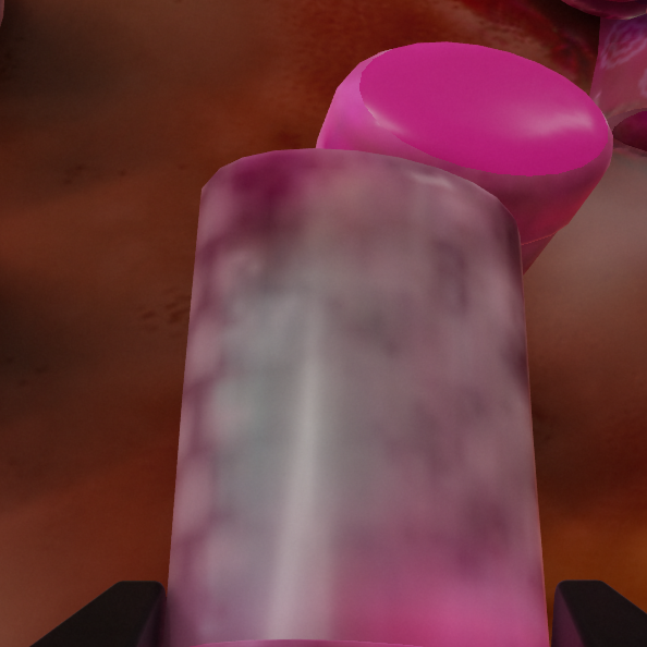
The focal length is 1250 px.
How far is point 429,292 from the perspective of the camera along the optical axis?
0.120 m

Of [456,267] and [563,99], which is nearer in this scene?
[456,267]

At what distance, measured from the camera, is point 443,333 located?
0.388ft

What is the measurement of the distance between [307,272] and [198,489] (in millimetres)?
23

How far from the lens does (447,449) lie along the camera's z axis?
113 mm

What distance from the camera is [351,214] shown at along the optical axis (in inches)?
4.78

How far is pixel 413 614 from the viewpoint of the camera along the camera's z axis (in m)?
0.103

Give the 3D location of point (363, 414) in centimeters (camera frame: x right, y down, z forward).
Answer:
(0.4, 0.8, 11.1)

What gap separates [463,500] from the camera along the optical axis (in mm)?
111

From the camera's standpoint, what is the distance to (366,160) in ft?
0.410

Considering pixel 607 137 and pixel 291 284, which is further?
pixel 607 137

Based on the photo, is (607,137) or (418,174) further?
(607,137)

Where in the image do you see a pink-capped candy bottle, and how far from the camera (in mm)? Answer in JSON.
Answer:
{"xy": [376, 404], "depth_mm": 112}

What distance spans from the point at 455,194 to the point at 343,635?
48 mm

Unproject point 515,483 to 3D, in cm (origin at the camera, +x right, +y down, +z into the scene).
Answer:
(1.8, 1.5, 11.6)

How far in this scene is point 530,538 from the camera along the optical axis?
116mm

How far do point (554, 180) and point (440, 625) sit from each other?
0.217 feet
